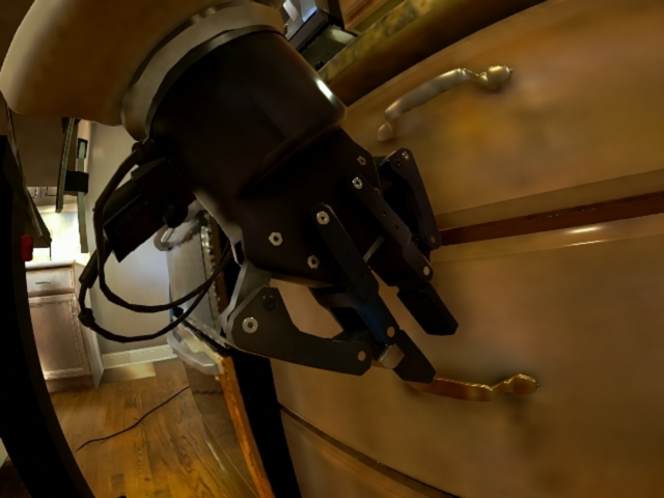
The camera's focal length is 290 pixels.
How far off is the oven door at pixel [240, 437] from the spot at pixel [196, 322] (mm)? About 294 millimetres
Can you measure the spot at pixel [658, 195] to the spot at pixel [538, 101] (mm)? About 103 millimetres
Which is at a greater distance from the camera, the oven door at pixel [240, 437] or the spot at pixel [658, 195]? The oven door at pixel [240, 437]
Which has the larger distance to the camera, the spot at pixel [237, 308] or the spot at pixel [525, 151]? The spot at pixel [525, 151]
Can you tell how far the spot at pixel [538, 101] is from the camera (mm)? About 129 millimetres
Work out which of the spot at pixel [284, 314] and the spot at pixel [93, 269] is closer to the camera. The spot at pixel [284, 314]
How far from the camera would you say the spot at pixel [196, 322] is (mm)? About 630 millimetres
